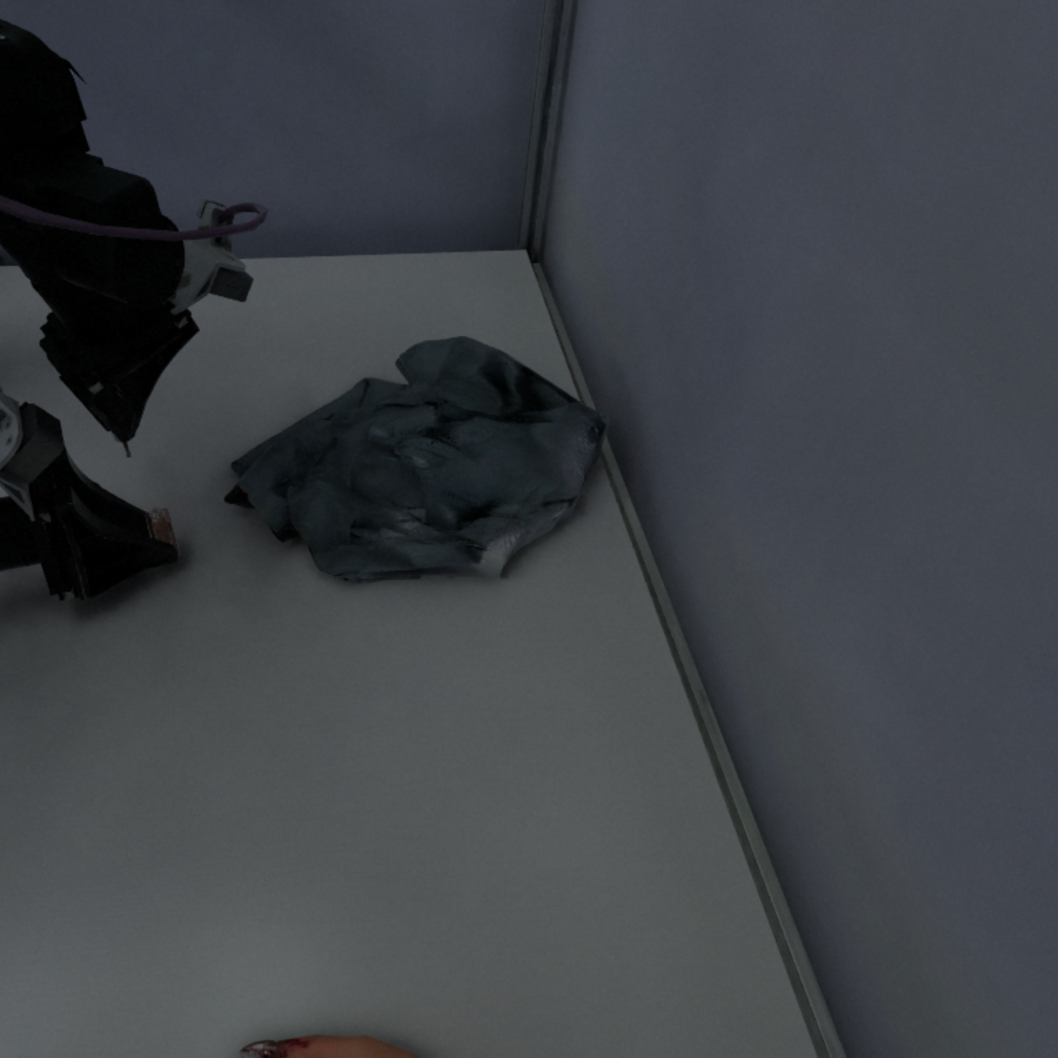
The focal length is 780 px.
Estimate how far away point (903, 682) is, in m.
0.42
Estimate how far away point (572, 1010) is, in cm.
47.5
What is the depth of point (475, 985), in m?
0.48
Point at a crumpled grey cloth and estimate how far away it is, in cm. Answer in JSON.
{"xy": [469, 405], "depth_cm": 75.2}
